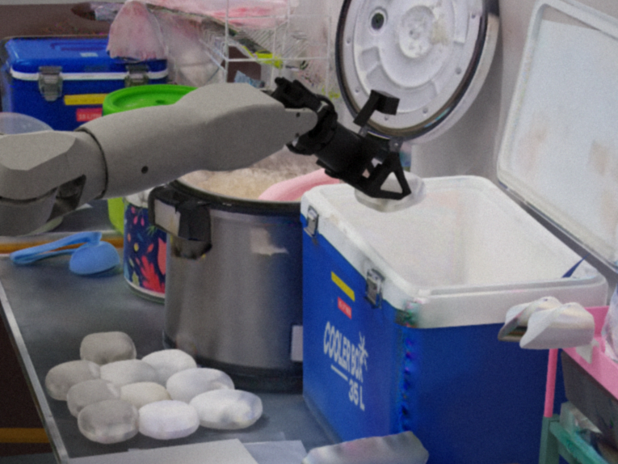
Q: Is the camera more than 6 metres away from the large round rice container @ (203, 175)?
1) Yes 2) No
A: 2
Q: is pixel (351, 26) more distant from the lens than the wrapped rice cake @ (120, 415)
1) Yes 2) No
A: 1
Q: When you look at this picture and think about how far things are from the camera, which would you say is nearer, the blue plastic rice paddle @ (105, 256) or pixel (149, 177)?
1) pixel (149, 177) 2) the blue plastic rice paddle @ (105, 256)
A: 1
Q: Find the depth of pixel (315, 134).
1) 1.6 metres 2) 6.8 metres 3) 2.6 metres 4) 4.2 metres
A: 3
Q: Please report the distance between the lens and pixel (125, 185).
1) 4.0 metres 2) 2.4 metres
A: 2
